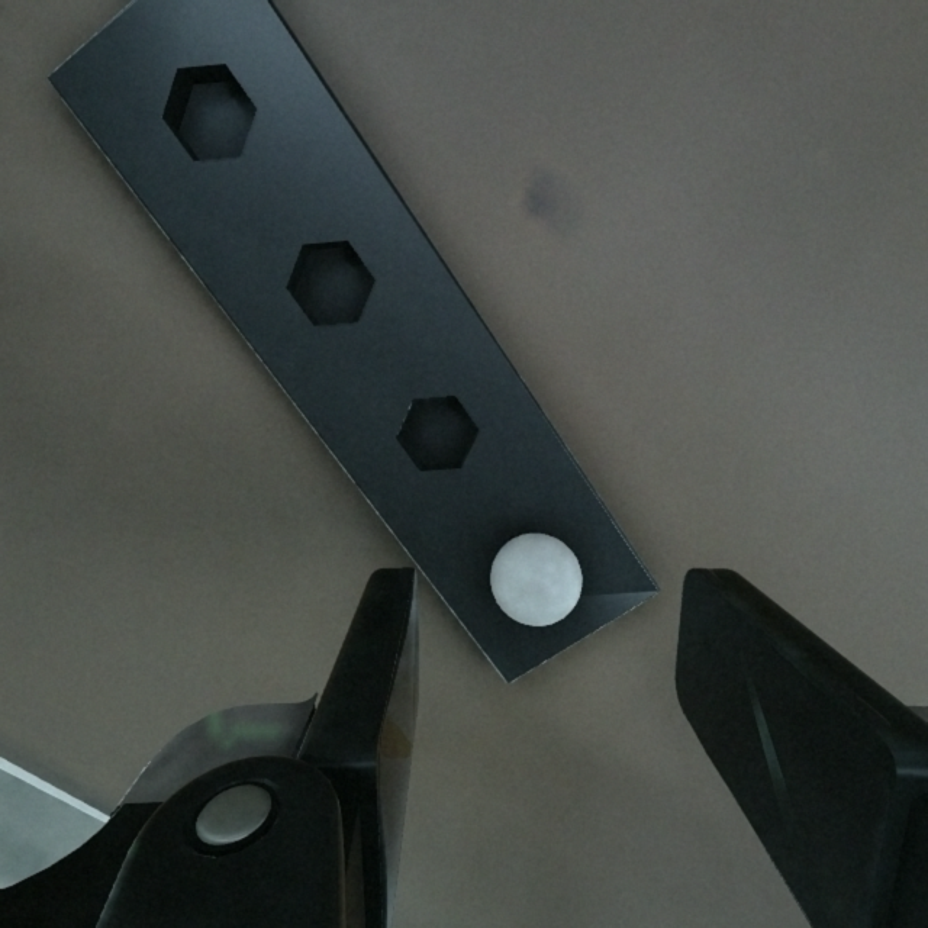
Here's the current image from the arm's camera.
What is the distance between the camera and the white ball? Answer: 4.1 inches from the camera.
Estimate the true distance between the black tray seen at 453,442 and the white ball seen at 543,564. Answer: Looks like 1.4 inches.
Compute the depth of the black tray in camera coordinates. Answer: About 4.6 inches.
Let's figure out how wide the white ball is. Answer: Just about 0.8 inches.
